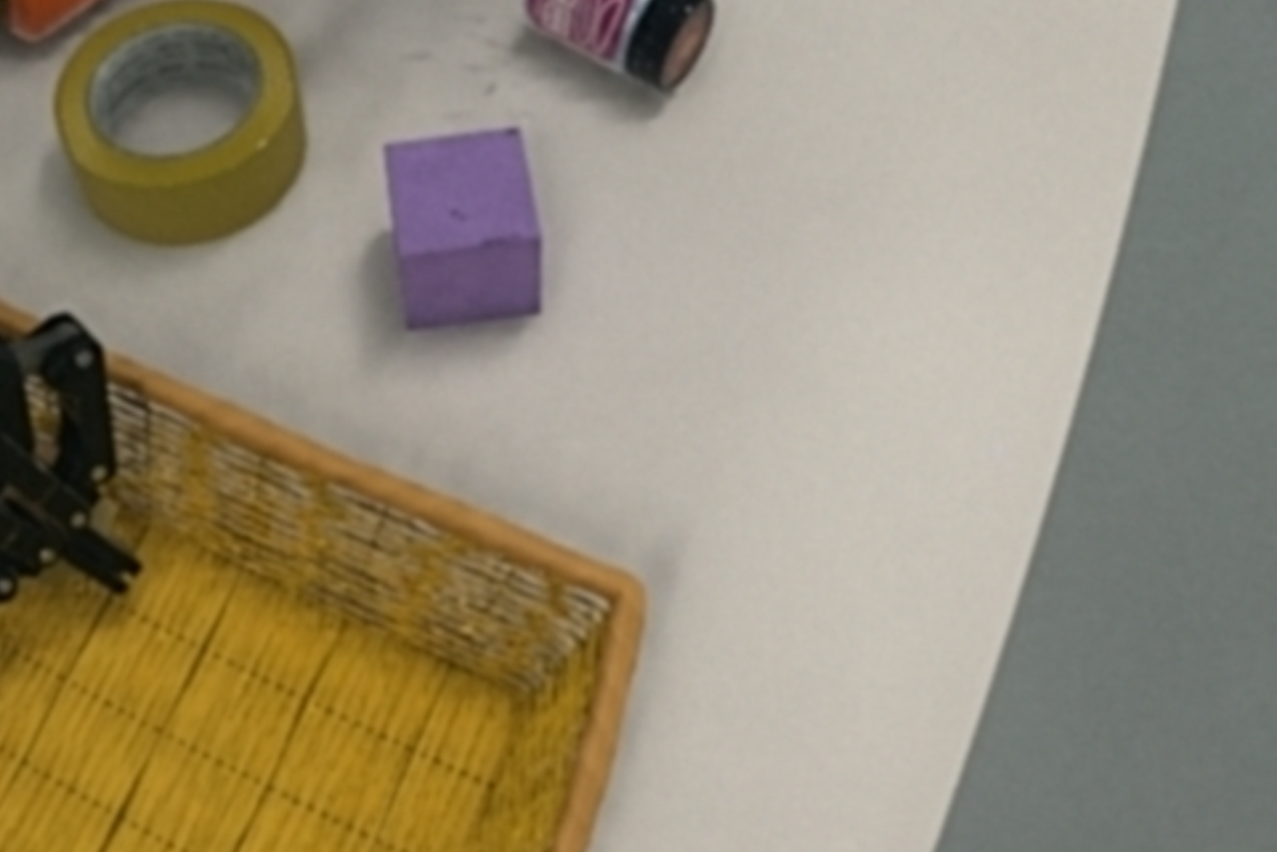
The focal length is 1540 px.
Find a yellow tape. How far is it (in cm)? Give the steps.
Location: (256, 173)
Edge pixels: (66, 151), (299, 92)
Apparent size = √((299 − 66)² + (151 − 92)²) = 240 px
Real size ≈ 10.6 cm
Depth = focal length × real size / apparent size = 1540 × 10.6 / 240 = 68.0 cm
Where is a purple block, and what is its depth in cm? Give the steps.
Location: (465, 200)
Edge pixels: (454, 135), (478, 320)
Apparent size = √((478 − 454)² + (320 − 135)²) = 187 px
Real size ≈ 7.9 cm
Depth = focal length × real size / apparent size = 1540 × 7.9 / 187 = 65.1 cm
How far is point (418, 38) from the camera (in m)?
0.747
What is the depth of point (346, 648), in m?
0.566
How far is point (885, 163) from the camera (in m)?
0.714
